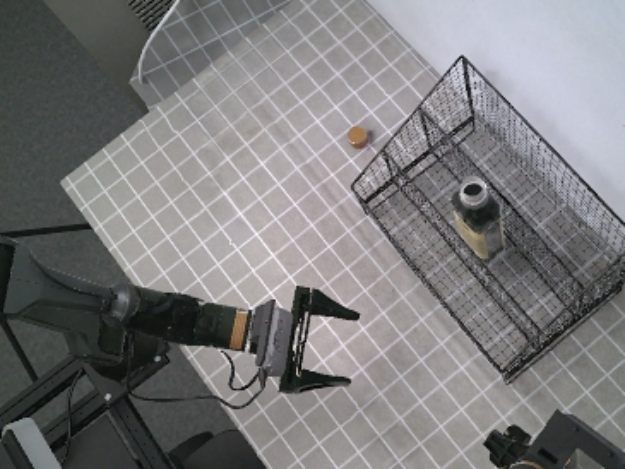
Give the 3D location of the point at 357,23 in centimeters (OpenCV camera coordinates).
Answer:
(7.7, -36.4, 159.4)

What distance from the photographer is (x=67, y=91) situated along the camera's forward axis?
2.583 m

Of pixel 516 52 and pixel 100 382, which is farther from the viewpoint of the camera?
pixel 100 382

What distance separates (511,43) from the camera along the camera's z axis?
3.756 feet

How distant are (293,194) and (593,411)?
581 mm

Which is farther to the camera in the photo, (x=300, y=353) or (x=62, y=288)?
(x=300, y=353)

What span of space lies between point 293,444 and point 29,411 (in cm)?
43.7

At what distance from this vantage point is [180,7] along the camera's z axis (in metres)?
1.672

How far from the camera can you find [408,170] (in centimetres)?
143.8

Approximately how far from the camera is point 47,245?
244.2 cm

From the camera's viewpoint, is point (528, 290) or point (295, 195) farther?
point (295, 195)

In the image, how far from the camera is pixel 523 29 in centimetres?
107.9

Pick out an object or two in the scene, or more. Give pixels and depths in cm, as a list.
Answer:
- tall dark seasoning bottle [475,214]: 118.9 cm
- black wire rack [526,358]: 128.5 cm

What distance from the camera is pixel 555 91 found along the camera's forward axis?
1125mm

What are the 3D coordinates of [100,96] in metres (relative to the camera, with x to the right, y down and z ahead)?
(-0.568, -0.371, 2.554)

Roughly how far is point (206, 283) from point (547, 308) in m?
0.539

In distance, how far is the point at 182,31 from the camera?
1.685 meters

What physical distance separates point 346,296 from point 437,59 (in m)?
0.411
